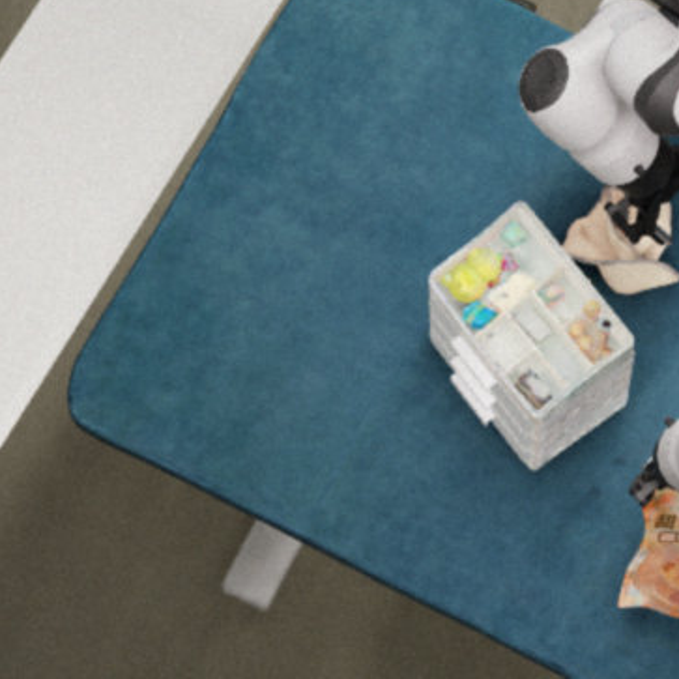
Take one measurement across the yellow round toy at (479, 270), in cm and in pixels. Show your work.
Actual size ≈ 6.7 cm
Opposite edges: (451, 295), (497, 256)
Size in the image = √((497 − 451)² + (295 − 256)²) = 60 px
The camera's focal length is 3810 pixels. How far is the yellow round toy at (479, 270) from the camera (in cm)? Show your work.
Depth = focal length × actual size ÷ size in the image = 3810 × 6.7 ÷ 60 = 425.4 cm
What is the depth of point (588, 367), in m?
4.232
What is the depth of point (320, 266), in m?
4.478
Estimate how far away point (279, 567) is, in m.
5.077
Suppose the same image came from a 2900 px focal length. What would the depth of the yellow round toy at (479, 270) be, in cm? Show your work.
Depth = focal length × actual size ÷ size in the image = 2900 × 6.7 ÷ 60 = 323.8 cm
